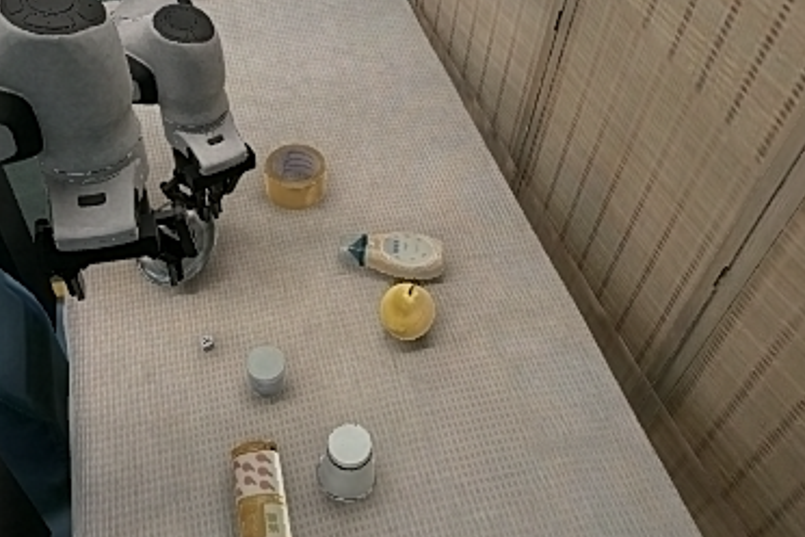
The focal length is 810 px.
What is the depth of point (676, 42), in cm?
105.0
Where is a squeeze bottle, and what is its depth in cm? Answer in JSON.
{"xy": [407, 245], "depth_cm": 120.3}
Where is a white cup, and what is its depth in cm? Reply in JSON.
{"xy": [347, 455], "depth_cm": 94.3}
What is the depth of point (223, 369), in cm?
110.9
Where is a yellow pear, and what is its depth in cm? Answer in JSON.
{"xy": [410, 315], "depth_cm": 109.4}
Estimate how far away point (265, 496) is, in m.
0.933
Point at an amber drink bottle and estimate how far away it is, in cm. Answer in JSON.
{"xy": [262, 499], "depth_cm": 93.2}
